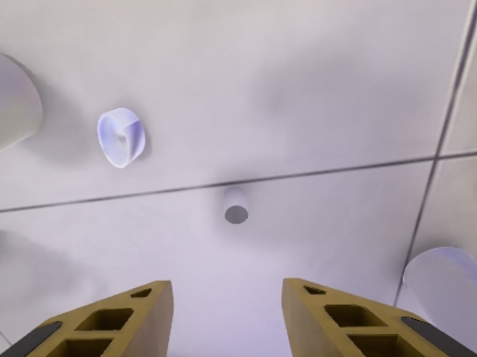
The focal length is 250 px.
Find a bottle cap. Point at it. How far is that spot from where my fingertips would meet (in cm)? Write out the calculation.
Where the fingertips would meet: pixel (227, 292), depth ≈ 9.1 cm
Bottle cap: pixel (117, 130), depth ≈ 15.9 cm
Forward = object depth - fingertip depth = 15.9 - 9.1 = 6.8 cm
Right of the fingertips ≈ -6.7 cm
Down from the fingertips ≈ -7.1 cm
Distance = √(forward² + right² + down²) = √(6.8² + (-6.7)² + (-7.1)²) = 11.9 cm
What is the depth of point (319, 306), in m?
0.07
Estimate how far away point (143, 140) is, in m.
0.16
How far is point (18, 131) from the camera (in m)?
0.14
